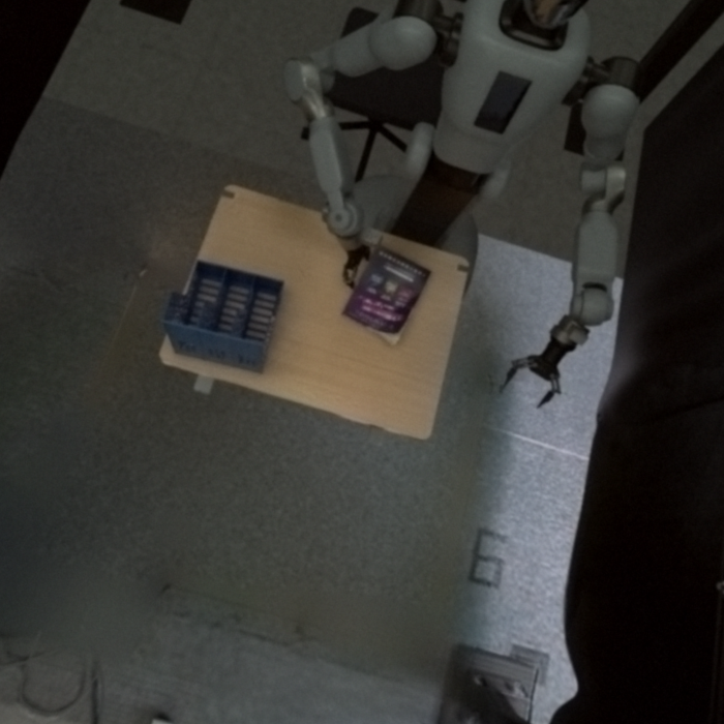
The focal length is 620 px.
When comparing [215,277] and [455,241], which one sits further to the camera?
[455,241]

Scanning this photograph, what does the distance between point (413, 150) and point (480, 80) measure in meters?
0.335

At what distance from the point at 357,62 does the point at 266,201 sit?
1.991 feet

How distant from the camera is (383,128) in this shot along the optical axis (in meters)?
2.572

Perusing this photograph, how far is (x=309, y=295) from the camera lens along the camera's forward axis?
182.4 centimetres

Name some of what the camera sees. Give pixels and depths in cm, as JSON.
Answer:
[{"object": "purple magazine", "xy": [387, 303], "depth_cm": 184.9}]

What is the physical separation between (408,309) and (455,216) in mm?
306

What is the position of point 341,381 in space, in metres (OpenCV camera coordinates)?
(-0.060, 0.051, 1.770)

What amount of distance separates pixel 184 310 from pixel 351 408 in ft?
1.765

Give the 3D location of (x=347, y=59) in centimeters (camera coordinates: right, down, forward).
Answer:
(-3.5, -68.5, 138.4)

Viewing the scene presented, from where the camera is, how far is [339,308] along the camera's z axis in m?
1.829

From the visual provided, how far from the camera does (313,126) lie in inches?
60.33

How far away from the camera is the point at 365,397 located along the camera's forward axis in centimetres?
177.0

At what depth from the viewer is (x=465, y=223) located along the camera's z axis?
2348 mm

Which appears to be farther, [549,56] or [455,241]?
[455,241]

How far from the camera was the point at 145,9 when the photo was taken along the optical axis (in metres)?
2.657

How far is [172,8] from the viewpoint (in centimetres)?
268.2

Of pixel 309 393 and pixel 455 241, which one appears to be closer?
pixel 309 393
